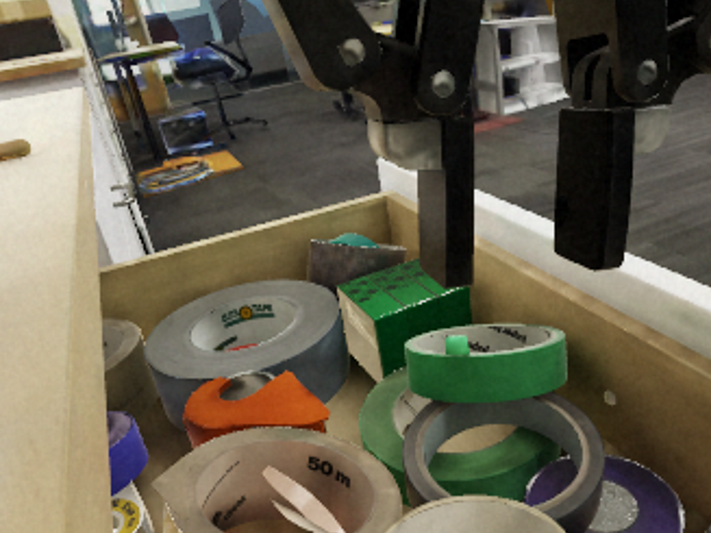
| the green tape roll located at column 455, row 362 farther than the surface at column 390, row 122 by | 17.6 cm |
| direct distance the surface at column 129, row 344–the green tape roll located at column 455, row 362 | 25.1 cm |
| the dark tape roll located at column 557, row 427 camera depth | 30.3 cm |
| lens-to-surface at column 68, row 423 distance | 17.4 cm |
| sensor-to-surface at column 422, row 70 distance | 12.1 cm |
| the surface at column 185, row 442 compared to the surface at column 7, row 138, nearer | the surface at column 185, row 442 |
